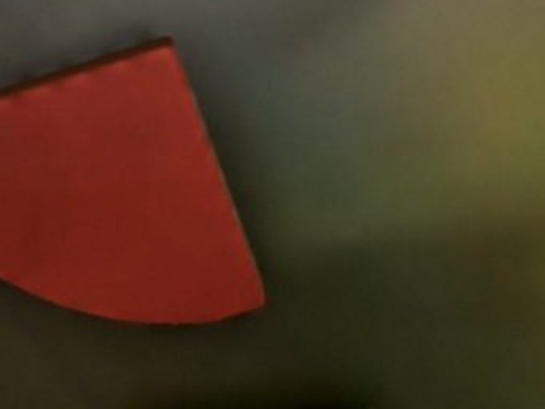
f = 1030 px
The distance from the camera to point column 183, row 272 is 88 millimetres.
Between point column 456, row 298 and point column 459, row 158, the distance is 14 millimetres.
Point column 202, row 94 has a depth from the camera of 85 millimetres.
